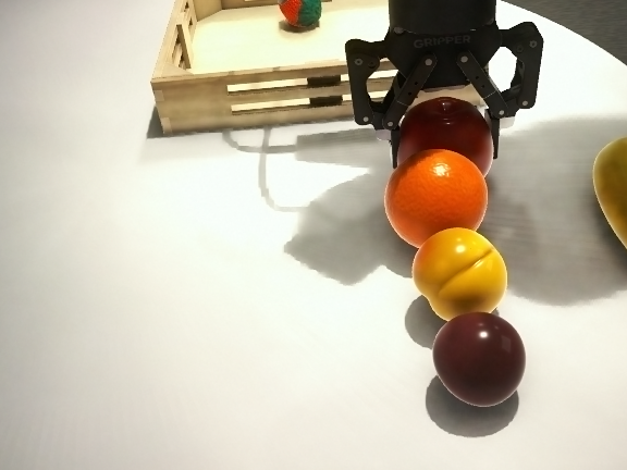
How far into the scene is the orange fruit at (454, 188), counting from the camera?
=> Roughly 51.1 cm.
How far into the scene is the yellow peach at (457, 281), counting from the camera?
=> Roughly 46.2 cm.
How far into the scene is the point at (576, 157), counting from the camera?
=> Roughly 63.3 cm.
How far into the scene is the dark plum at (467, 363), counting from the camera?
=> Roughly 41.7 cm.
